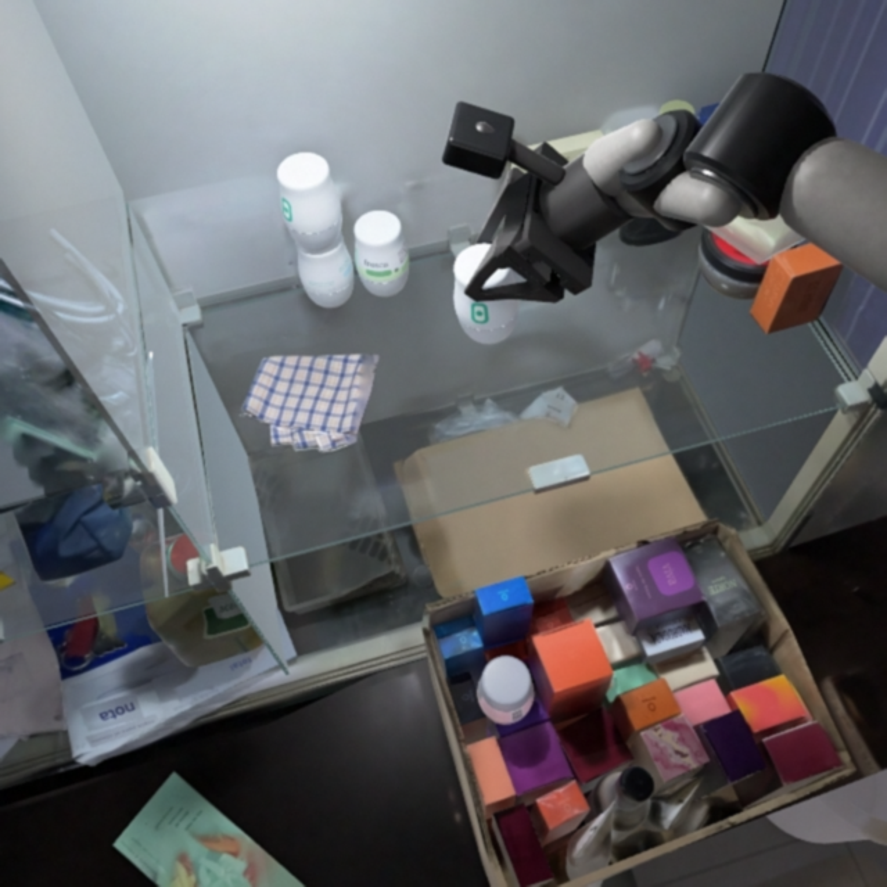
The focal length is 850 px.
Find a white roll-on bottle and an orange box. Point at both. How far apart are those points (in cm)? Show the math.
White roll-on bottle: pixel (385, 240), depth ≈ 81.4 cm
Orange box: pixel (796, 280), depth ≈ 77.0 cm
Offset across the image ≈ 37.8 cm
Depth offset = 81.4 - 77.0 = 4.4 cm
Distance = √(offset across the image² + depth offset²) = √(37.8² + 4.4²) = 38.1 cm
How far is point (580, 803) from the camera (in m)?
0.775
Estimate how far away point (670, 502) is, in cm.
107.6
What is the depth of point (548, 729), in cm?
84.2
